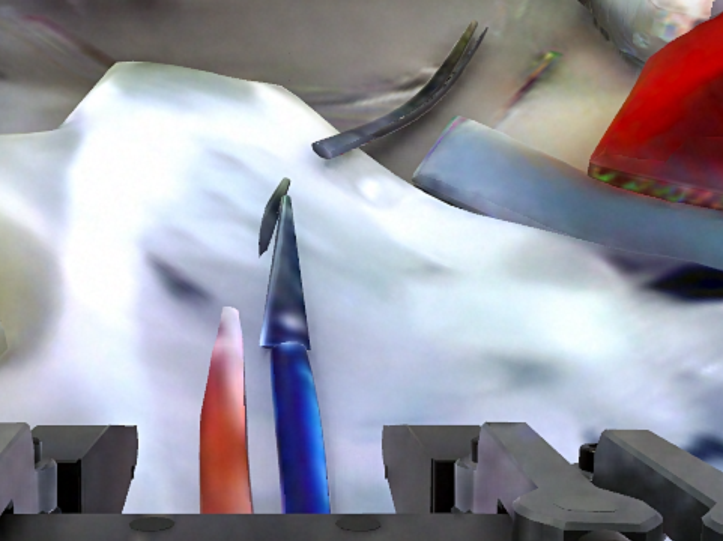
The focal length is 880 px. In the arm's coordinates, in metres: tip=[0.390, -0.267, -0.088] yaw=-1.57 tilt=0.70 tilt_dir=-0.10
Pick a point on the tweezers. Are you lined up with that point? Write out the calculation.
Tweezers: at (436, 93)
Spot straight below the gripper: (252, 464)
Offset right in the picture ≈ 0.059 m
Offset up in the picture ≈ 0.138 m
Picture right, in the arm's axes = (cos(yaw), sin(yaw)) = (cos(-1.57), sin(-1.57)) = (0.001, -1.000)
Picture up, in the arm's axes = (-sin(yaw), cos(yaw)) = (1.000, 0.001)
Move = offset right × picture right + offset up × picture up = 0.059 × (0.001, -1.000) + 0.138 × (1.000, 0.001) = (0.138, -0.059) m
Goal = tip + move = (0.390, -0.267) + (0.138, -0.059) = (0.528, -0.326) m
Length of the move = √(0.138² + (-0.059)²) = 0.150 m
Lined up (within 0.02 m)? 0.150 ≥ 0.02, so no
